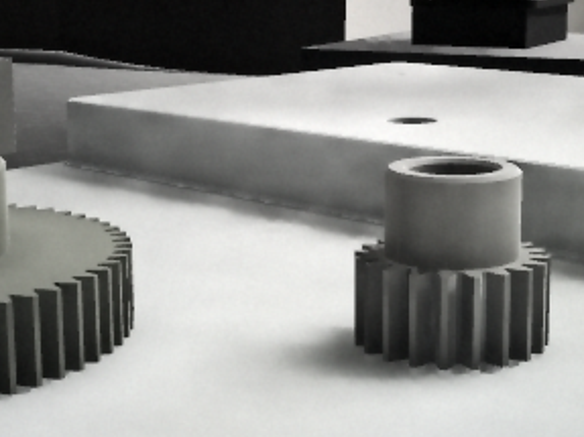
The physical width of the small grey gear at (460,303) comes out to 2.2 centimetres.
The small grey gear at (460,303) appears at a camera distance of 15.0 centimetres.
